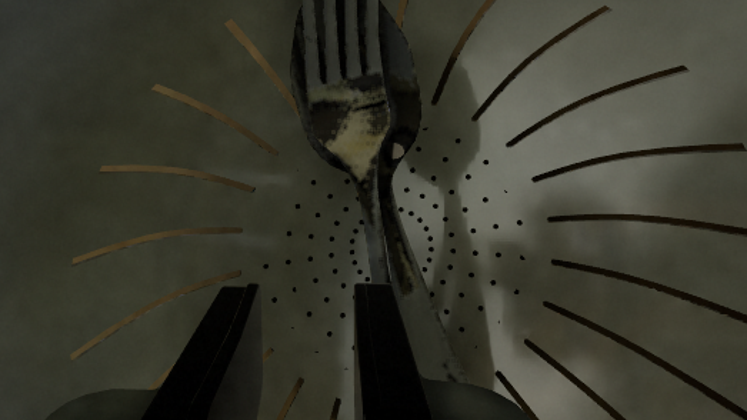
Distance between end-effector fingertips and the fork at x=359, y=136, in centimeters? Use a full sentence.
Answer:
Right now, the fork at x=359, y=136 is 8.0 cm from the gripper tips.
How should the TCP move, along its own three axes, to reach the spot at pixel x=79, y=247, in centimeters? Use a full sentence.
Answer:
Seen from the gripper's frame, the fingertips reach the spot at pixel x=79, y=247 by moving 7.1 cm to the left, 0.1 cm up and 5.3 cm forward.
As viewed from the wrist camera, by how much is the spot at pixel x=349, y=52 above or below the gripper's line, in centimeters? Use a full sentence.
Answer:
Relative to where the jaws point in the wrist view, the spot at pixel x=349, y=52 is 5.9 cm up.
Would the spot at pixel x=349, y=52 remain out ahead of the end effector after it moves 10 cm forward? (yes/no)
Answer:
No.
